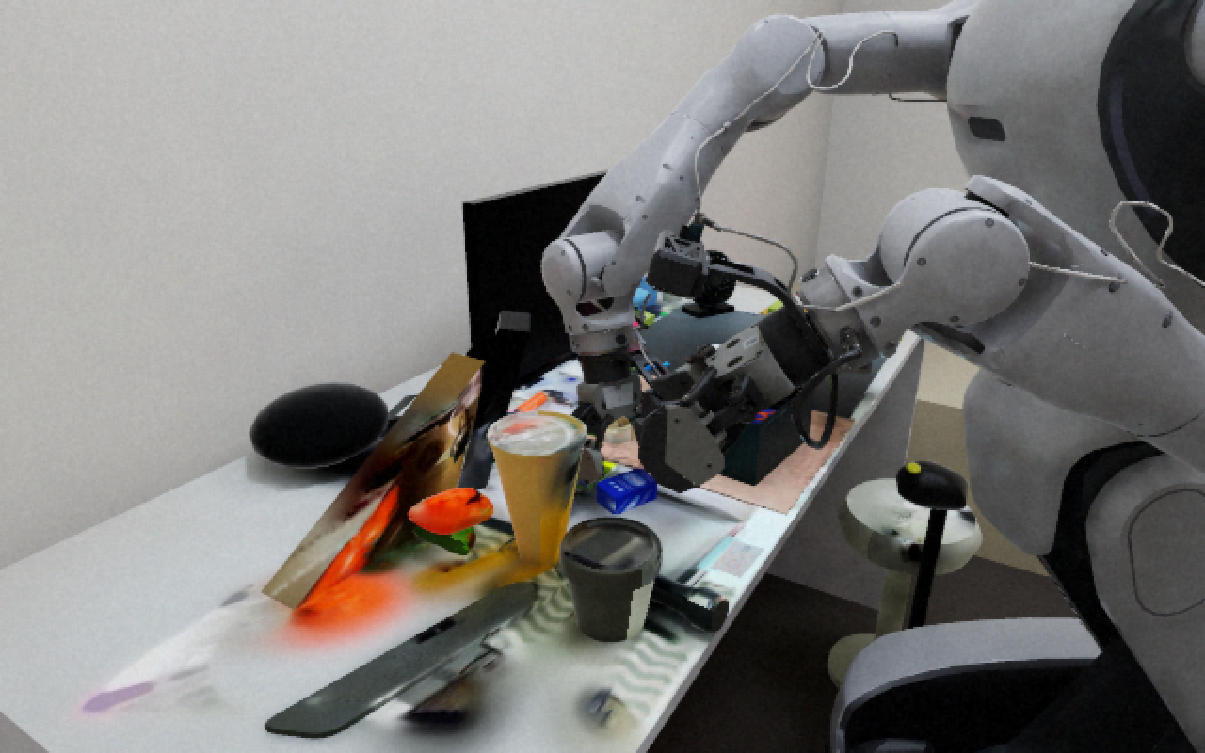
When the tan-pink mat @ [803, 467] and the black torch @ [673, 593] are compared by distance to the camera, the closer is the black torch.
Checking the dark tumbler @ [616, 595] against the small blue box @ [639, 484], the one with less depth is the dark tumbler.
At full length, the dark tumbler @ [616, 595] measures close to 0.11 m.
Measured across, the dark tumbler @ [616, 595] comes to 0.08 m.
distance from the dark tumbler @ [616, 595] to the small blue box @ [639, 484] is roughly 0.26 m
